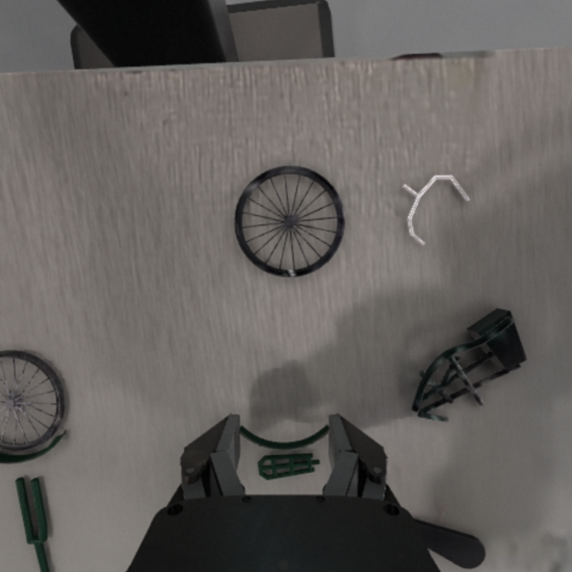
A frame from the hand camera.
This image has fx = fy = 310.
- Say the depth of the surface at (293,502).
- 99 mm
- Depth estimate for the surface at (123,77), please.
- 189 mm
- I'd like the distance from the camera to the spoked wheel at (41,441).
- 200 mm
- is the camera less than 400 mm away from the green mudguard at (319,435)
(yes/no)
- yes
